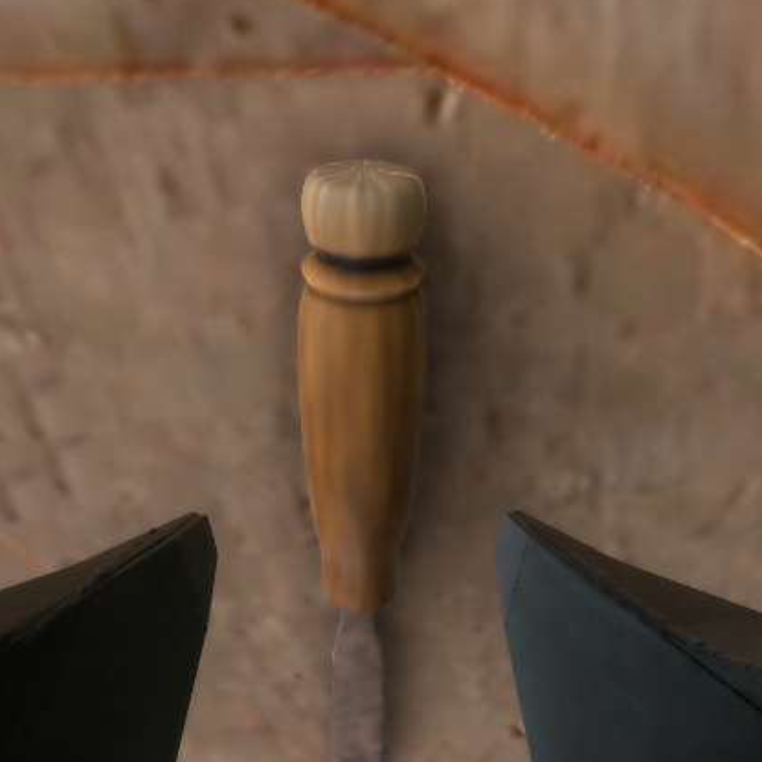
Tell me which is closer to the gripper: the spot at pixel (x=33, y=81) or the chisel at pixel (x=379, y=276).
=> Checking the spot at pixel (x=33, y=81) against the chisel, the one nearer my gripper is the chisel.
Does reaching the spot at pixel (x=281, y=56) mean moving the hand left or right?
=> With the gripper as reference, the spot at pixel (x=281, y=56) sits to the left.
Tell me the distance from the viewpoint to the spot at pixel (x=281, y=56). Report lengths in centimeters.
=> Seen from the camera, the spot at pixel (x=281, y=56) lies at a depth of 11.2cm.
